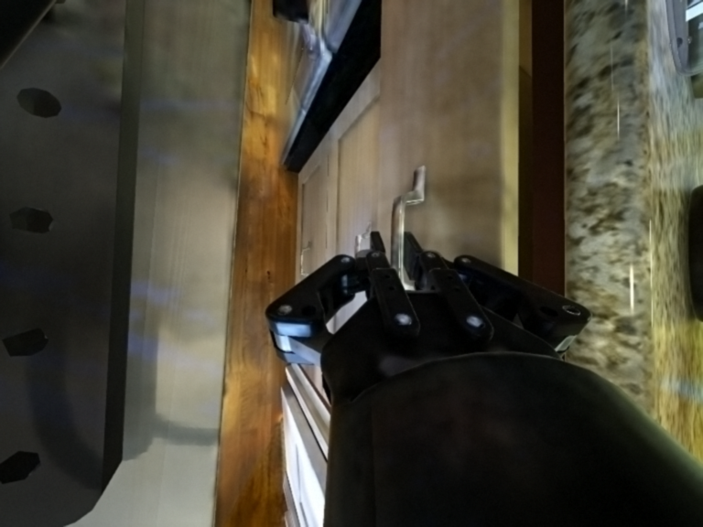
measured depth of pixel (125, 505): 63mm
estimated depth of pixel (498, 105): 129mm
depth of pixel (123, 461): 63mm
real distance pixel (492, 317) to pixel (125, 505): 135mm
depth at pixel (492, 317): 86mm
